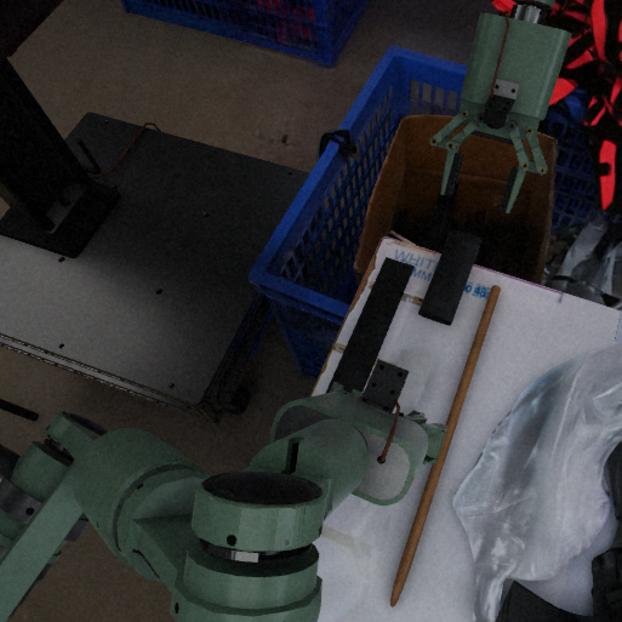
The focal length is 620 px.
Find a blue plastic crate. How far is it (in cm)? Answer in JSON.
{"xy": [424, 70], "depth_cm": 132.6}
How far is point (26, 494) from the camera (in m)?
0.45
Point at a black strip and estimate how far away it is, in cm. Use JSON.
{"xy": [372, 340], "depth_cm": 68.8}
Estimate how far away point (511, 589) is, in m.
0.55
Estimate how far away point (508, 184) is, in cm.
69.2
